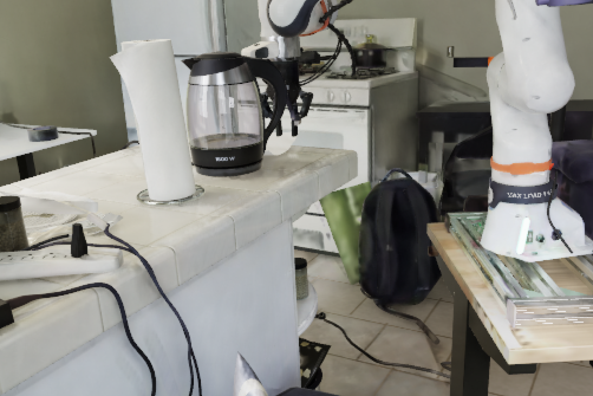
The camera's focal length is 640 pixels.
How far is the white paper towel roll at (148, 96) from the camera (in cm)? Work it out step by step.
Physical span: about 28.2 cm
Endpoints: (139, 40), (166, 200)
Span in the image = sqrt((166 - 139)^2 + (200 - 40)^2) = 162 px
Distance = focal length * physical span / span in the image = 640 * 28.2 / 162 = 111.4 cm
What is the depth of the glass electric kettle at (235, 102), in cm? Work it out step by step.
Physical span: about 23.2 cm
Endpoints: (232, 52), (241, 167)
Span in the image = sqrt((241 - 232)^2 + (167 - 52)^2) = 115 px
Distance = focal length * physical span / span in the image = 640 * 23.2 / 115 = 129.1 cm
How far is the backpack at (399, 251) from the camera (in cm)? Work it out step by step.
Physical span: about 62.6 cm
Endpoints: (399, 167), (399, 317)
Span in the image = 317 - 167 = 150 px
Distance = focal length * physical span / span in the image = 640 * 62.6 / 150 = 267.1 cm
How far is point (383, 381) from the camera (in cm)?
223.0
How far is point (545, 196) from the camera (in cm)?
122.2
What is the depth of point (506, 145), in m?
1.209
